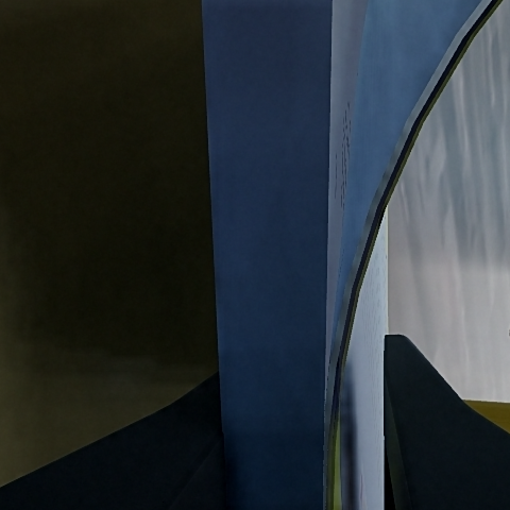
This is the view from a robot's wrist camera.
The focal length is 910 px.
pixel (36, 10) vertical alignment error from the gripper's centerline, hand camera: up: 28 mm
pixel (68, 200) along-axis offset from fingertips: 85 mm
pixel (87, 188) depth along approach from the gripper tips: 92 mm
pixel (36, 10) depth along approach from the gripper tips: 91 mm
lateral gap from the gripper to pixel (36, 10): left: 67 mm
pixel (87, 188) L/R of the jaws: left
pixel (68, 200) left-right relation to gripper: left
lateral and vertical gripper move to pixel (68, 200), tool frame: left: 65 mm, down: 13 mm
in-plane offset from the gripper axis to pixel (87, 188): left: 63 mm, down: 14 mm
